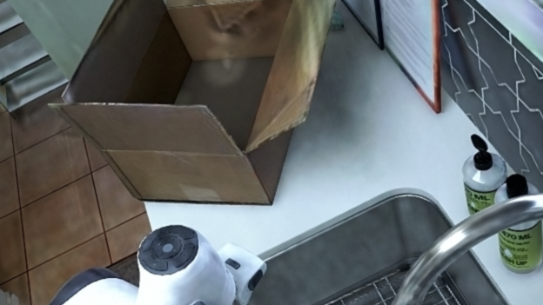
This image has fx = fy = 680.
Tell me how far into the scene the brown cardboard box seen at (237, 96) sits, measured from the camera. Answer in meters. Round it. Leave out the unit.
=> 1.5
What's the z-distance of pixel (134, 207) from the camera? Answer in meters. Round it. Leave out the unit.
=> 2.7
Between the sink bottom grid seen at (406, 266) and the metal tap spout seen at (445, 249), which is further from where the shot was taken?
=> sink bottom grid
Tell me whether pixel (453, 96) is closer to the camera than pixel (164, 61).
=> yes
I want the one farther from the camera, pixel (329, 295) or pixel (185, 79).
=> pixel (185, 79)
Calculate the distance from the brown cardboard box seen at (237, 96) to the metal tap spout seen at (445, 249). Answer in meters. Round it. Leave out the unit.
=> 0.9
nearer the camera? pixel (43, 297) or pixel (206, 195)
=> pixel (206, 195)
